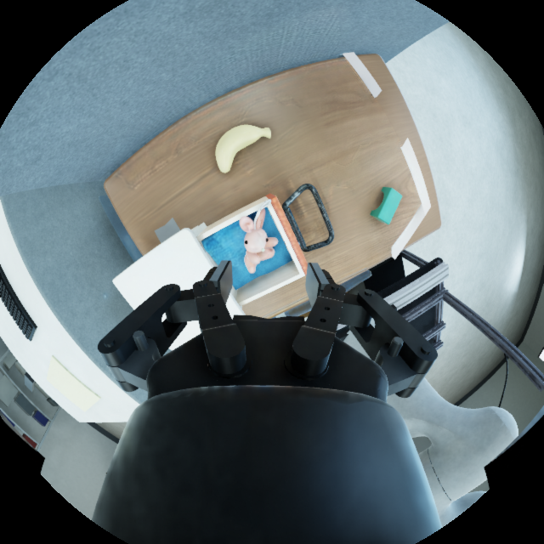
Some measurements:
Where does the yellow toy banana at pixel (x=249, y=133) sit laterally compared with the fingertips? No need to be exact.
3 cm left

Required end-effector translation to the green arch block? No need to be exact.
20 cm right, 4 cm up, 19 cm forward

sideways move needed to align with the drawer at pixel (x=289, y=269)? No need to be exact.
3 cm right

The drawer at pixel (x=289, y=269): how far in front of the fingers, along the direction the hand points? No need to be exact.
Approximately 14 cm

Teleop check — nudging the hand 40 cm forward, would it still be short of the yellow toy banana? (yes/no)
No

